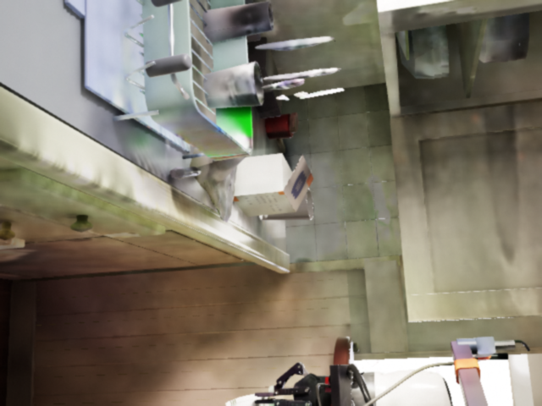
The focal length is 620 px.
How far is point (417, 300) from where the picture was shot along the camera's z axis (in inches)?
47.25

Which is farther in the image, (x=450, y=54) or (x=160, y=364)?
(x=160, y=364)

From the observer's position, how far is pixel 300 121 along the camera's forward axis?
1885mm

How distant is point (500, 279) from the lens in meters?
1.178

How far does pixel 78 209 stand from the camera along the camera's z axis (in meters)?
0.962

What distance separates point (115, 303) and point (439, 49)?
1.245 m

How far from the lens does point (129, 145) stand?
2.726 feet

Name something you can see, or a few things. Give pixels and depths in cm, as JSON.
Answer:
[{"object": "red jar", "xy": [279, 128], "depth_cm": 167.6}, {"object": "kitchen drawer", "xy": [35, 200], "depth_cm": 88.8}, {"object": "utensil", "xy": [178, 172], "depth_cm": 95.6}, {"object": "dish rack", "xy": [225, 137], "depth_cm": 89.8}]

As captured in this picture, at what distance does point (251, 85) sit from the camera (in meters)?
1.004

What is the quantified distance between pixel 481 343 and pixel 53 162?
58.5 cm

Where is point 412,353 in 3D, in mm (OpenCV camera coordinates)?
(383, 411, 1687)

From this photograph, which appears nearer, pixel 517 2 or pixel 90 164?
pixel 90 164

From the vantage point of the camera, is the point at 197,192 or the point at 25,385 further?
the point at 25,385

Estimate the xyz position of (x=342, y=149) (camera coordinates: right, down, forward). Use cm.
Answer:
(21.2, -15.9, 183.8)

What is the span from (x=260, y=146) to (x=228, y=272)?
44.3 cm

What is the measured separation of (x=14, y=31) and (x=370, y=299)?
131.8cm

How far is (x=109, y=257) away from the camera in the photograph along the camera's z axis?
1595mm

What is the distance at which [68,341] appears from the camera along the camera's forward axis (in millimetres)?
1923
